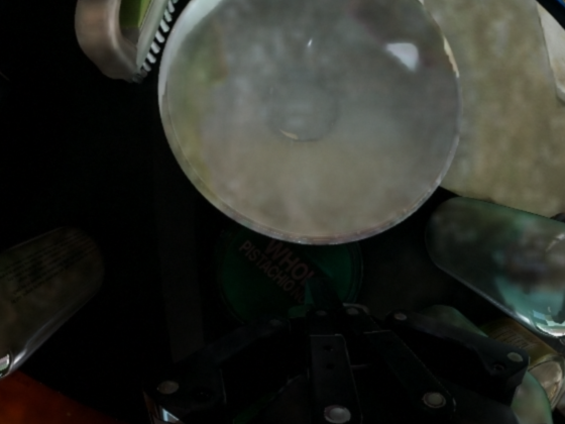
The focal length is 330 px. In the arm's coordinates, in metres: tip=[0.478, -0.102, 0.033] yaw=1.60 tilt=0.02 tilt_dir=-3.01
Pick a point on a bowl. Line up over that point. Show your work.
Bowl: at (328, 57)
Going straight down, the gripper lands at: (311, 284)
Offset right in the image ~ 0.006 m
Offset up in the image ~ 0.122 m
Image right, in the arm's axes = (cos(yaw), sin(yaw)) = (cos(1.60), sin(1.60)) = (-0.029, 1.000)
Image up, in the arm's axes = (-sin(yaw), cos(yaw)) = (-1.000, -0.029)
Move = offset right * image right + offset up * image up = 0.006 * (-0.029, 1.000) + 0.122 * (-1.000, -0.029) = (-0.122, 0.002) m
Target = tip + move = (0.478, -0.102) + (-0.122, 0.002) = (0.356, -0.100) m
Distance to move = sqrt((-0.122)**2 + 0.002**2) = 0.122 m
Lined up to begin with (within 0.02 m)? 0.122 >= 0.02, so no
